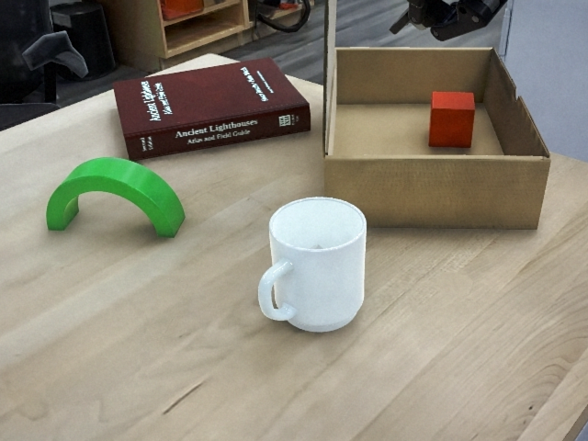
- Report the depth value at the brown cardboard box near [361, 93]. (Unit: mm)
- Roughly 921 millimeters
- What's the depth of the green arch block near [130, 186] in this frame? (Unit: mm)
- Roughly 645 millimeters
- Which one's nearer, the spot at pixel [160, 276] or the white mug near [323, 305]?
- The white mug near [323, 305]
